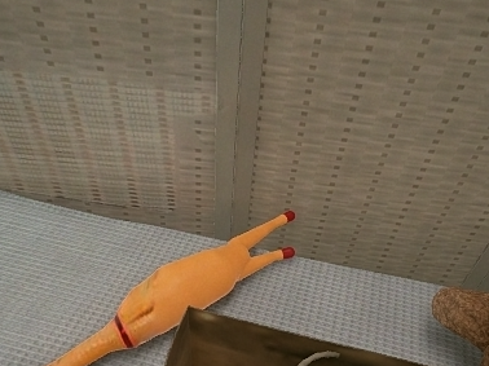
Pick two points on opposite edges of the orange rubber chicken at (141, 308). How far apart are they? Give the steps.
Actual size ≈ 6.3 cm
Endpoints: (131, 291), (157, 335)
Size in the image = √((157 − 131)² + (335 − 291)²) = 51 px
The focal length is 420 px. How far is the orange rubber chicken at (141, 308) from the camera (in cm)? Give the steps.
Depth = focal length × actual size ÷ size in the image = 420 × 6.3 ÷ 51 = 51.9 cm
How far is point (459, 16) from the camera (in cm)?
48.3
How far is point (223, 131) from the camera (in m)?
0.613
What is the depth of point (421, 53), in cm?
51.6
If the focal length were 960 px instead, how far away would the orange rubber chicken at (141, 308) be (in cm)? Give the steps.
Depth = focal length × actual size ÷ size in the image = 960 × 6.3 ÷ 51 = 118.6 cm
